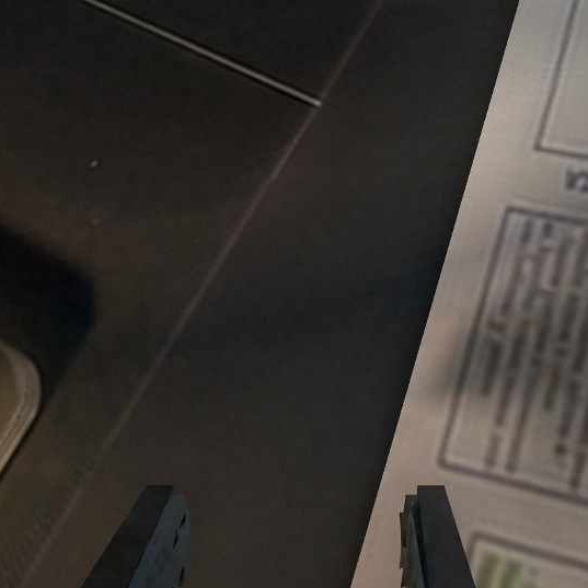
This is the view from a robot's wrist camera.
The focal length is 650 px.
Counting only the direction the gripper points, pixel [361, 245] is ahead of the jaw tips by 3.4 inches.
The z-distance from the camera to pixel [228, 548] is 6.3 inches.
Depth aside, aligning with pixel [361, 245] needs a move of 0.4 inches right and 1.0 inches up.
For the fingers to line up with pixel [228, 548], the hand should shift 0.9 inches left.
